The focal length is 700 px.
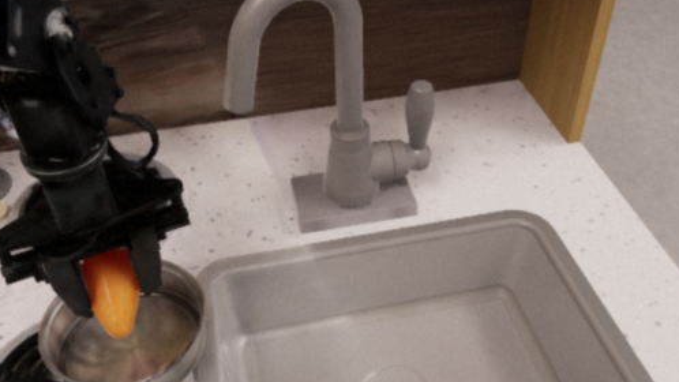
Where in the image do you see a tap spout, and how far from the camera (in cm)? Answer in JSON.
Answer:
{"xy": [346, 112], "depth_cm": 48.5}

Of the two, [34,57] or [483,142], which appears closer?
[34,57]

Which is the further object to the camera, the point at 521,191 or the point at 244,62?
the point at 521,191

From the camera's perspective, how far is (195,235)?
0.529 m

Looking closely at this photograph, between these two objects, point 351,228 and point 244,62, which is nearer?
point 244,62

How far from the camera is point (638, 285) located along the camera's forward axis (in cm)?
48.3

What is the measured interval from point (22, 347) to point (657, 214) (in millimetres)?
1274

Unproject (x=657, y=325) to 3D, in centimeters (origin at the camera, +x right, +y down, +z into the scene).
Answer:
(20.6, 8.7, 45.8)

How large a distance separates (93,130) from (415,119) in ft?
0.805

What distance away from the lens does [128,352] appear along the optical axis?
16.75 inches

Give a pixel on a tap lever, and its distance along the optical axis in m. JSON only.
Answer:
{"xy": [417, 127], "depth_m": 0.506}

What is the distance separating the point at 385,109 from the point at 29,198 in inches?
12.34

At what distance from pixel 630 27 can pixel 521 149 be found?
1.569m

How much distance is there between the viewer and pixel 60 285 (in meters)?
0.361

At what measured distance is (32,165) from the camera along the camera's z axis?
31.7cm

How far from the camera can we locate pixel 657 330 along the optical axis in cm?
45.5

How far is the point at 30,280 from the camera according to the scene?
0.499 meters

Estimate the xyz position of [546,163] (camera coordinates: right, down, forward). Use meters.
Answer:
(0.172, -0.023, 0.583)

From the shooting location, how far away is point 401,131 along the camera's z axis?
0.620 meters
